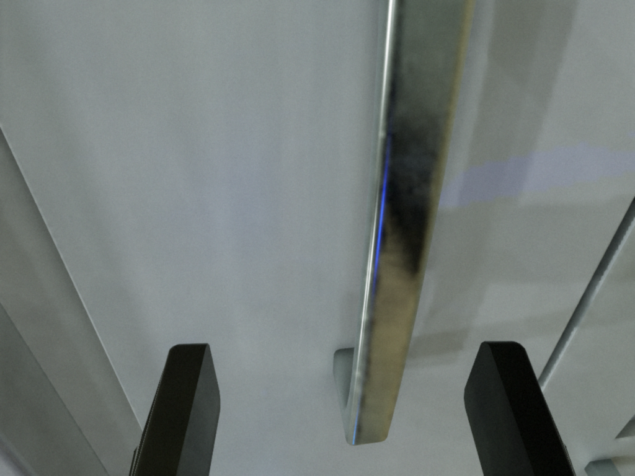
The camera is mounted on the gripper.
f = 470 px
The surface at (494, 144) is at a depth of 12.0cm.
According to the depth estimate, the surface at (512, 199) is 13.3cm from the camera.
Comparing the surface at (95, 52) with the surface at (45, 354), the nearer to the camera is the surface at (95, 52).
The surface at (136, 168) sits 11.0cm from the camera.
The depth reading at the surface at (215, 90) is 10.1cm.
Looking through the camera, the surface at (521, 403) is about 7.9cm away.
